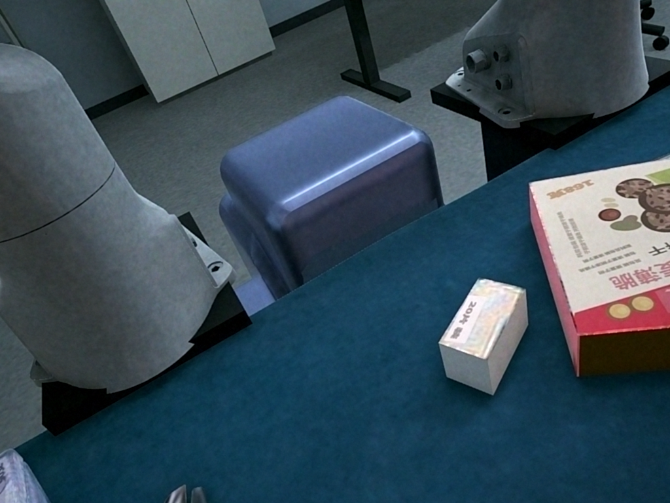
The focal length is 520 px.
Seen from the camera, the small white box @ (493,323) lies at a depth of 32 cm.
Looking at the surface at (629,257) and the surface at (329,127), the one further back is the surface at (329,127).
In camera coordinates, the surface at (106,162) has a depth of 36 cm.
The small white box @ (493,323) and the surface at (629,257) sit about 10 cm from each other.
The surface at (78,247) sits 34 cm from the camera.
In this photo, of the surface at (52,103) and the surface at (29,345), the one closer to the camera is the surface at (52,103).
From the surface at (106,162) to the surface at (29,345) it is 16 cm.
